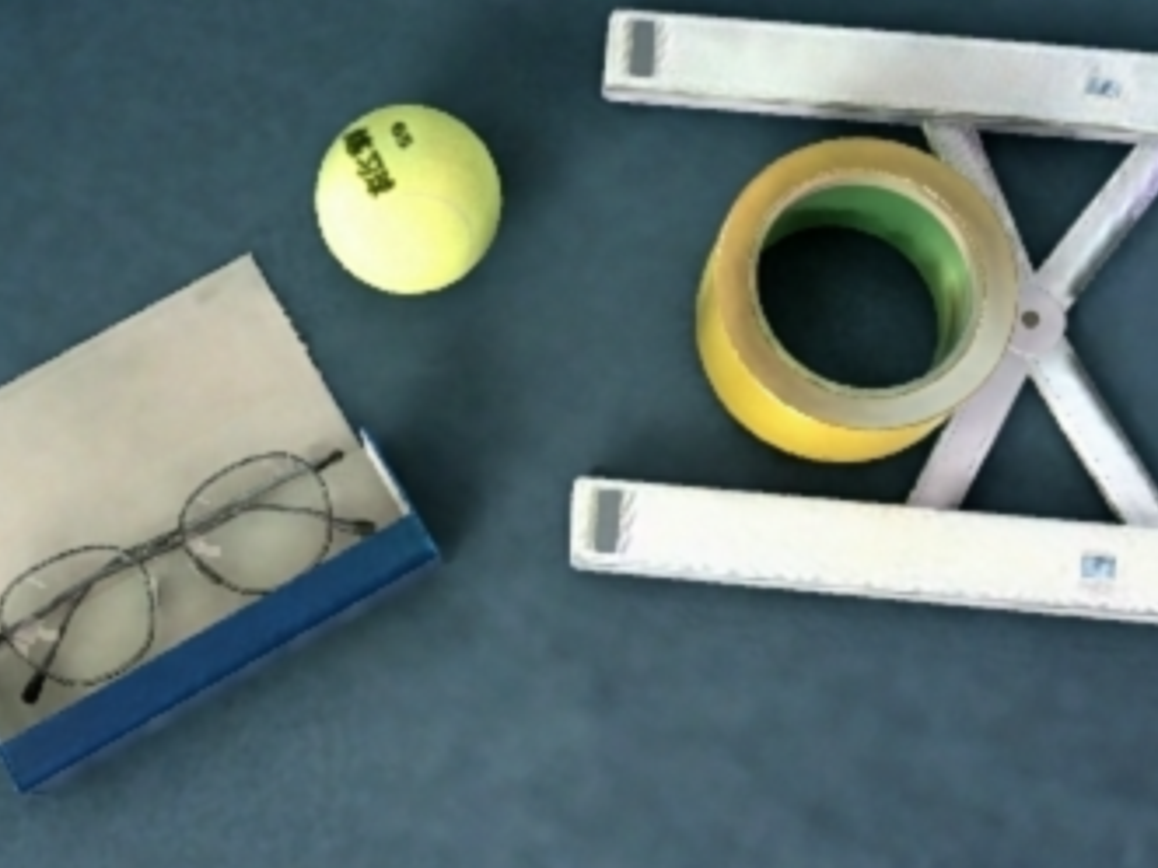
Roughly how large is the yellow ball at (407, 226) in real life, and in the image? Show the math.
Actual span ≈ 6.5 cm
Opposite edges: (407, 105), (407, 294)
Apparent span = 294 - 105 = 189 px
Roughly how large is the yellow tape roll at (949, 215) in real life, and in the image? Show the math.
Actual span ≈ 11.5 cm
Opposite edges: (734, 414), (968, 180)
Apparent span = √((968 - 734)² + (414 - 180)²) = 331 px
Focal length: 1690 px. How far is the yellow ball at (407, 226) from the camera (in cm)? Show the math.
Depth = focal length × actual span / apparent span = 1690 × 6.5 / 189 = 58.1 cm
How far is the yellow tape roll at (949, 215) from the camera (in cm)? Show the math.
Depth = focal length × actual span / apparent span = 1690 × 11.5 / 331 = 58.7 cm
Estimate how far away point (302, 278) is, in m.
0.635
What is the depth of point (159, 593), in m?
0.602
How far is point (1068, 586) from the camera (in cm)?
60.0
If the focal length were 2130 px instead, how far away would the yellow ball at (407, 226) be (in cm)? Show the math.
Depth = focal length × actual span / apparent span = 2130 × 6.5 / 189 = 73.3 cm
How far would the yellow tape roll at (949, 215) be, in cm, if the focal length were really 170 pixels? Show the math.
Depth = focal length × actual span / apparent span = 170 × 11.5 / 331 = 5.9 cm
